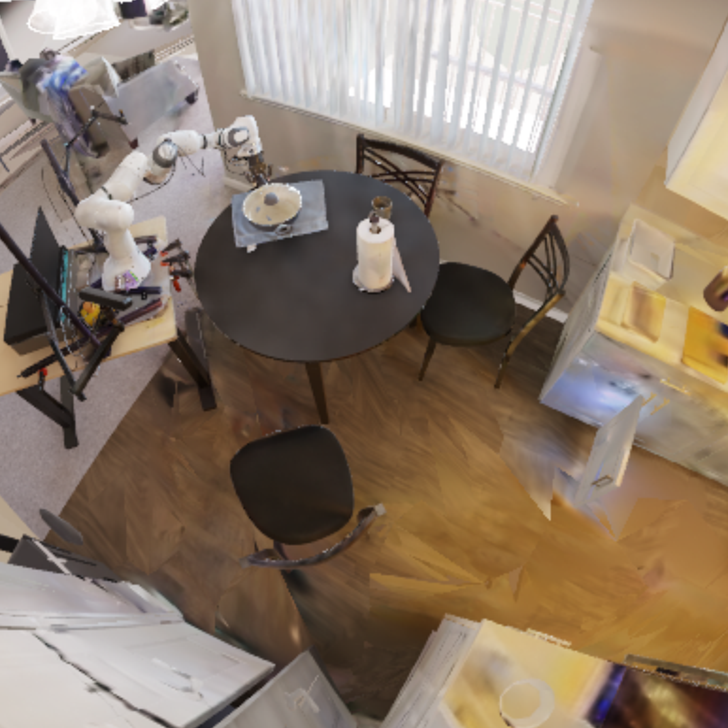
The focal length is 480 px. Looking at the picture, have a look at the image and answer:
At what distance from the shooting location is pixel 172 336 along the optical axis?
67.69 inches

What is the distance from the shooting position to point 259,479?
5.962 ft

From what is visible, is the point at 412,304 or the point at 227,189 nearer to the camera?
the point at 412,304

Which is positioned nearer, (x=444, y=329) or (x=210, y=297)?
(x=210, y=297)

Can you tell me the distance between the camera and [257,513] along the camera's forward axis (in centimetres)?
175.3

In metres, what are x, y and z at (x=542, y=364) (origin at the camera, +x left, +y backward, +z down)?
(-0.992, -2.545, 0.015)

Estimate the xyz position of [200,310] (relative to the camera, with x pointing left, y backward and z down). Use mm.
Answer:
(975, -2733, -307)

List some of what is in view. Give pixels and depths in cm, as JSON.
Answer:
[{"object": "white paper towel roll", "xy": [370, 259], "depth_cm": 170.0}, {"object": "chair", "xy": [300, 498], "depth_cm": 178.6}]

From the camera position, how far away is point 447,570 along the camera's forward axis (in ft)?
6.783

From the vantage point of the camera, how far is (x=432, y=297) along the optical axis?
220.8 centimetres

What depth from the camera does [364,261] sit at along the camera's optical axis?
1.726m

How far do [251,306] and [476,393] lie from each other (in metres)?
1.268

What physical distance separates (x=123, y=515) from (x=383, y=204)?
6.551 feet

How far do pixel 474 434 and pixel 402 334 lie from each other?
68.3 cm

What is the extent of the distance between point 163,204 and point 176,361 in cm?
133.8

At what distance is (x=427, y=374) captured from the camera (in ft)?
8.307

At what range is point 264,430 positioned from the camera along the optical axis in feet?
7.860
